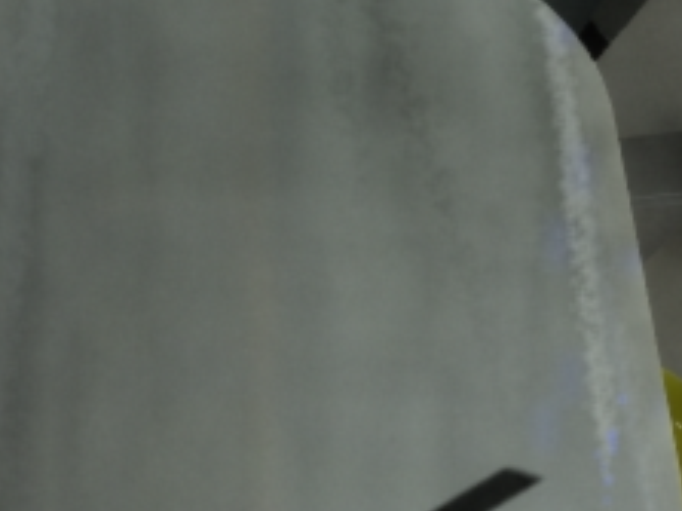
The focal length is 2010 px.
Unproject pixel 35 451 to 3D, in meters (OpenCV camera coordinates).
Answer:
(-0.024, 0.016, 0.160)

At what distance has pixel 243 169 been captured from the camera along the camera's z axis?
17.3 cm

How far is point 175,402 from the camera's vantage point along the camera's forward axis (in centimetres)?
16.0

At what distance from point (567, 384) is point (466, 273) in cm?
1.2

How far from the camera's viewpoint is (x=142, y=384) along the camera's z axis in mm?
161

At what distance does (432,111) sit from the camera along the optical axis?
0.598 ft

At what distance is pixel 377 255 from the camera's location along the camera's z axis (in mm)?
170

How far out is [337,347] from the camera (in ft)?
0.536

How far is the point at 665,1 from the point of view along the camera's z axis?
1.133 feet

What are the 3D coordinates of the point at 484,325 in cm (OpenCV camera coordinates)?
(1.2, 0.6, 17.0)

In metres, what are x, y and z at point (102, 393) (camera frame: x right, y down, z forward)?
(-0.019, 0.011, 0.161)

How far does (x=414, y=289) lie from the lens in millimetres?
169

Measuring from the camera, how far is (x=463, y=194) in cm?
17.8

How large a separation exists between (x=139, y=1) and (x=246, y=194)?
26 mm
